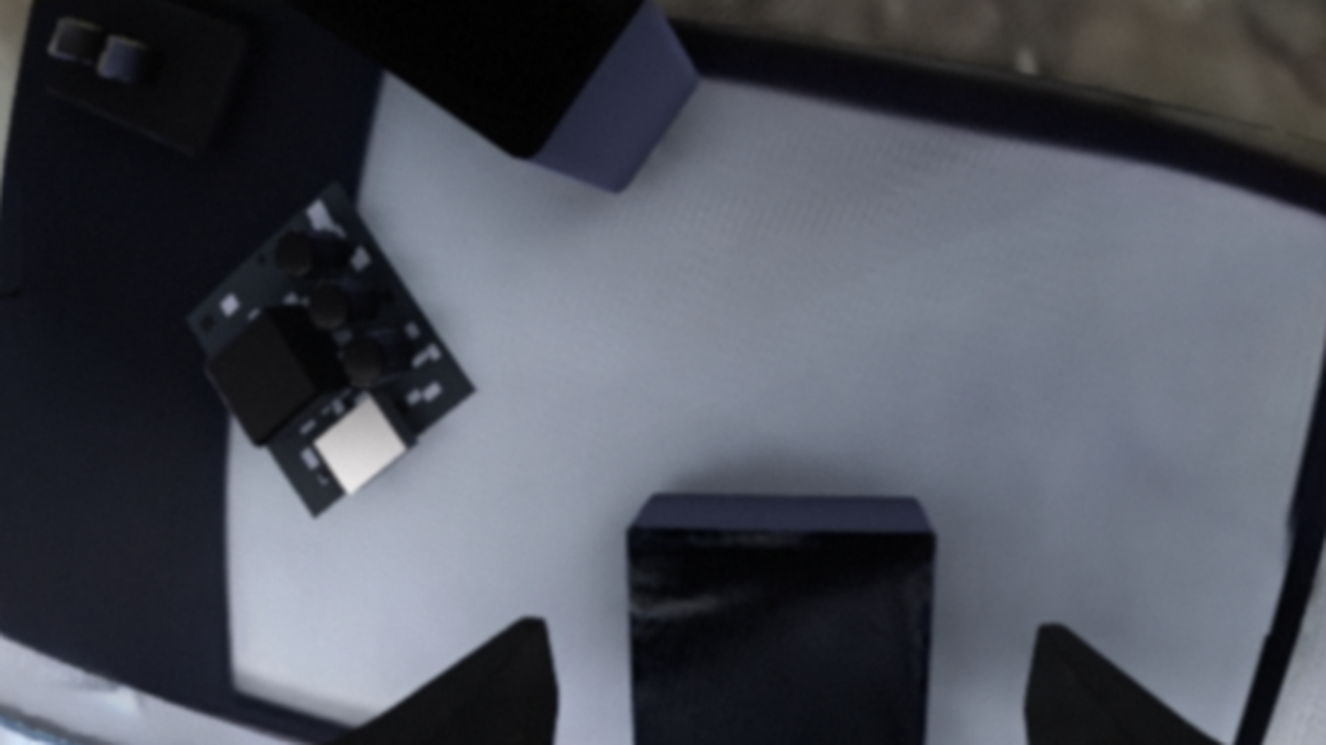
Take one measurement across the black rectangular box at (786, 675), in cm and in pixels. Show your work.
True size: about 4.1 cm
Endpoints: (630, 675), (929, 675)
Apparent size = 929 - 630 = 299 px
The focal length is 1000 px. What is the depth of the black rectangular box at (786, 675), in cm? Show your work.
Depth = focal length * true size / apparent size = 1000 * 4.1 / 299 = 13.7 cm
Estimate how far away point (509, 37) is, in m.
0.146
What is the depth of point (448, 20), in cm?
14.6
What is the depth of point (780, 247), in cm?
15.1
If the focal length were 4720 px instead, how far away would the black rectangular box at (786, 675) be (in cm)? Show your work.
Depth = focal length * true size / apparent size = 4720 * 4.1 / 299 = 64.7 cm
